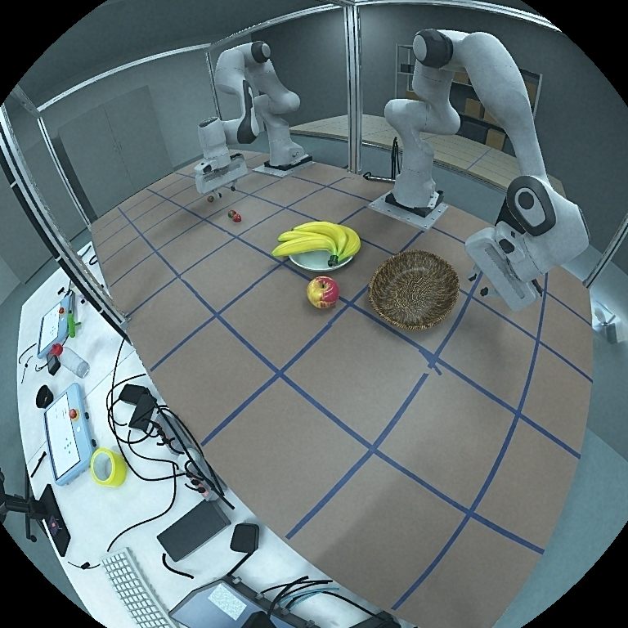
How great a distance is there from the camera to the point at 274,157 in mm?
1150

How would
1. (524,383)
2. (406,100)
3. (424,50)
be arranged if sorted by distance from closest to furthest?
1. (424,50)
2. (524,383)
3. (406,100)

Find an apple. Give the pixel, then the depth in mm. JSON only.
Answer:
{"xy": [328, 291], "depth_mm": 580}

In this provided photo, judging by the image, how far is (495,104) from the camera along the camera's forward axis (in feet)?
0.90

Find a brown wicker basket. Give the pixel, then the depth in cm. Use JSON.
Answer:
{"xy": [419, 303], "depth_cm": 61.5}

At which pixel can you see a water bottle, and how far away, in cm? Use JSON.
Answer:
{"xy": [77, 366], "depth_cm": 58.0}

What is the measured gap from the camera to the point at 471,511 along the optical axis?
12.44 inches

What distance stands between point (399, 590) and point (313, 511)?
230mm

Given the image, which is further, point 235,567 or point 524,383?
point 524,383

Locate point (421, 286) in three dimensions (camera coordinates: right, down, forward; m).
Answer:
(0.287, -0.073, 0.650)

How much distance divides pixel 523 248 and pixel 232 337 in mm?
648

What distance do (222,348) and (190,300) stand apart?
0.21m

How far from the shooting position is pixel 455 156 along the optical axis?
1.39m

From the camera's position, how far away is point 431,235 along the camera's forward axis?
79.7cm

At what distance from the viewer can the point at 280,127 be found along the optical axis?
3.347ft

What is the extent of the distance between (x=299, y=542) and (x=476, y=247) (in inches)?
25.07

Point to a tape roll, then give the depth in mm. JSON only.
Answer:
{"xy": [99, 460], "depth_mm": 436}

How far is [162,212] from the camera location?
1076 millimetres

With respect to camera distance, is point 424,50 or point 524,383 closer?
point 424,50

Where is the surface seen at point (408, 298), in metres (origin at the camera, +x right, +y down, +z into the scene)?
(0.240, -0.041, 0.628)

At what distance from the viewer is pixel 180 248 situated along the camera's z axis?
0.84 m
